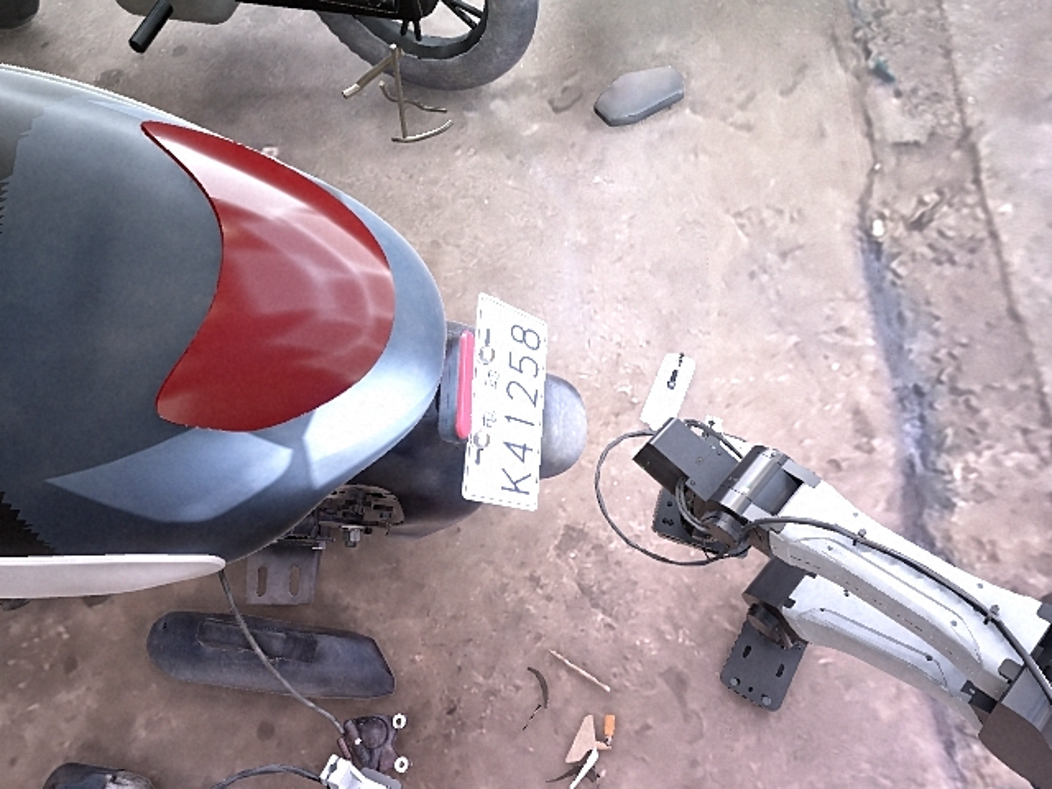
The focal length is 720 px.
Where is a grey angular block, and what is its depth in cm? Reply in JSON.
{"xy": [627, 104], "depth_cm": 119.6}
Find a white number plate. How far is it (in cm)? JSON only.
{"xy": [512, 456], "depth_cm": 62.9}
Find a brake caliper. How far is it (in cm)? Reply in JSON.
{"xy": [375, 729], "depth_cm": 80.0}
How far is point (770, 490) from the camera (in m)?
0.590
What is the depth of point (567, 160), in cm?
118.3
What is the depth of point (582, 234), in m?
1.116
